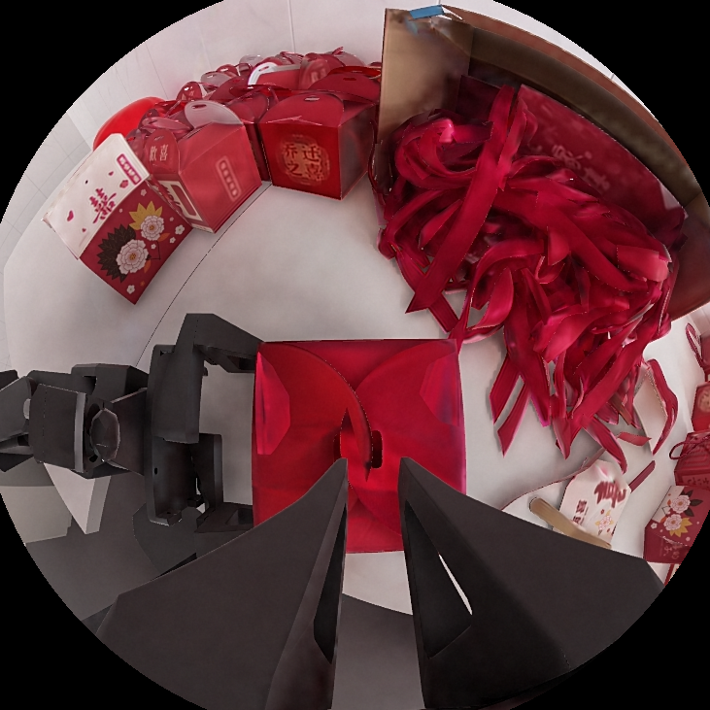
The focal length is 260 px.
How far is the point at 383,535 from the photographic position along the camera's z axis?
0.299 feet

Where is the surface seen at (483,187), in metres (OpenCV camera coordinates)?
(0.093, -0.123, 0.150)

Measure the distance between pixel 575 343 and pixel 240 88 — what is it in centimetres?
45.4

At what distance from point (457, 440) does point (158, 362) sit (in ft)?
0.50

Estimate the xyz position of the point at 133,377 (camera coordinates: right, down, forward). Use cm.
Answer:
(-13.4, 1.3, 12.0)

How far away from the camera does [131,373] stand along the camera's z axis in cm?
11.8

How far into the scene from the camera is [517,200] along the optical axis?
0.15 meters

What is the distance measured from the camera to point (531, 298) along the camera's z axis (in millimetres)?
173

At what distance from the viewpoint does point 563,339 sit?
158mm

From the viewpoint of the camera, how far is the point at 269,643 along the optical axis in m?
0.01

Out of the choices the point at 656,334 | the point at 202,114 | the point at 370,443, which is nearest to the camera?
the point at 370,443

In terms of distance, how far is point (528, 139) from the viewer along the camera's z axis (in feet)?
0.43

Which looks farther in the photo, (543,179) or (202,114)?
(202,114)

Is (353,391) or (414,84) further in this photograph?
(414,84)

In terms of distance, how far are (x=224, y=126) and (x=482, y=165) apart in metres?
0.26

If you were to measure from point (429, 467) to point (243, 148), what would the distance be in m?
0.33

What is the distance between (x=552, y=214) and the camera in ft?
0.45
